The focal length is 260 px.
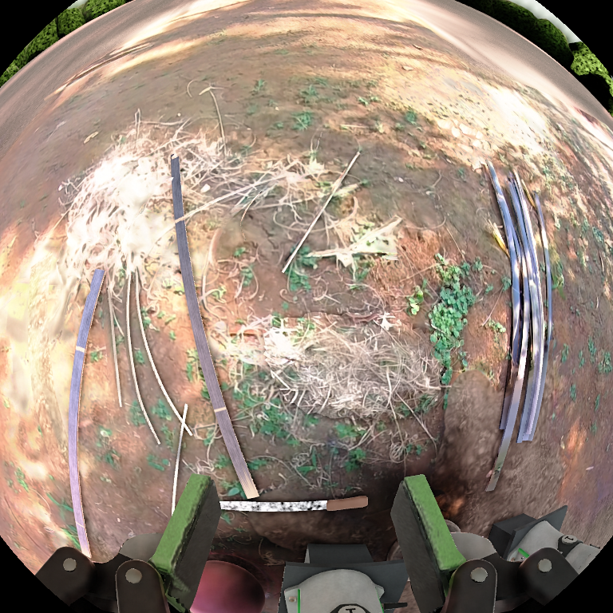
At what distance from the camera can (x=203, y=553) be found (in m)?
0.05

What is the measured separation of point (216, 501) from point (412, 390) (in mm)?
498

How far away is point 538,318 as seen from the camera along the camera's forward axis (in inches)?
21.57

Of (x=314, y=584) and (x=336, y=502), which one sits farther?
(x=336, y=502)

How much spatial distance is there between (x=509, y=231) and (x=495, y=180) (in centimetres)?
21.7

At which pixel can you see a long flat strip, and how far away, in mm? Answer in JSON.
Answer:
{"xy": [246, 485], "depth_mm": 444}

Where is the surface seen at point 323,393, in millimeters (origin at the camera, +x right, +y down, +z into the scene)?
(33, 167, 489)

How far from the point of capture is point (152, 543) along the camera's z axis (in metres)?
0.04

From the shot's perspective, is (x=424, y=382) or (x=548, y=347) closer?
(x=424, y=382)

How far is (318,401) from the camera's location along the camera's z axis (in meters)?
0.49

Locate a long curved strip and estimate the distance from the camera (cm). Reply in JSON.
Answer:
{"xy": [524, 330], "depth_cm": 52.7}

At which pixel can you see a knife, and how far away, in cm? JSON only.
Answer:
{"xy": [353, 502], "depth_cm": 44.3}

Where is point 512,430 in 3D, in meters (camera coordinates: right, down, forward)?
(0.529, 0.318, 0.477)

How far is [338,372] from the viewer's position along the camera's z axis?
507mm

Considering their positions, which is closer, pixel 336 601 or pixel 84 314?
pixel 336 601

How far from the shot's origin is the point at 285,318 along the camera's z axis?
53.6cm

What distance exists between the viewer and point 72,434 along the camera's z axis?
16.61 inches

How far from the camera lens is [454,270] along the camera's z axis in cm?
57.6

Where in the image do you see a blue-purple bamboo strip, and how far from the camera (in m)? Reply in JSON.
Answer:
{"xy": [79, 350], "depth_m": 0.473}

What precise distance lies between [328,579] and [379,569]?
0.321ft

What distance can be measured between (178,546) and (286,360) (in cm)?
46.3
